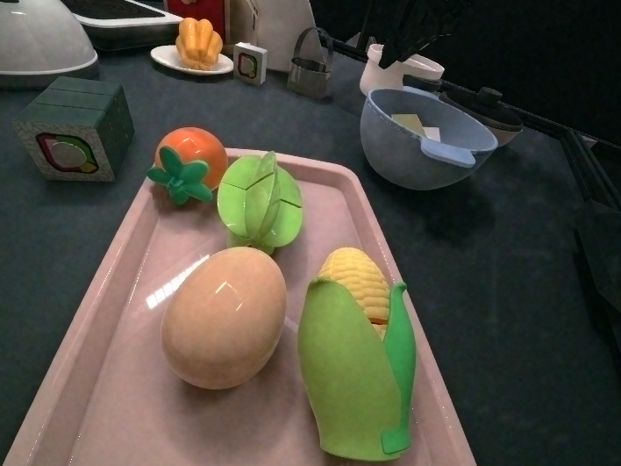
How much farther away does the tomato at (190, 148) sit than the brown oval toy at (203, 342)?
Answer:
By about 0.068 m.
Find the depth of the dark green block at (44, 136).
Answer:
The depth is 0.135 m.
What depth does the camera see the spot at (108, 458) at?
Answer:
0.079 m, roughly.
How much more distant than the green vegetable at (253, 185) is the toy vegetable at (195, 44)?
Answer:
0.161 m behind.
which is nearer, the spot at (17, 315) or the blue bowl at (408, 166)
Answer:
I'd say the spot at (17, 315).
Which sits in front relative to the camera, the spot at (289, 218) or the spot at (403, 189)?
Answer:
Looks like the spot at (289, 218).
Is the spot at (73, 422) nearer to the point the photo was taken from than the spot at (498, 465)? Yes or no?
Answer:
Yes.
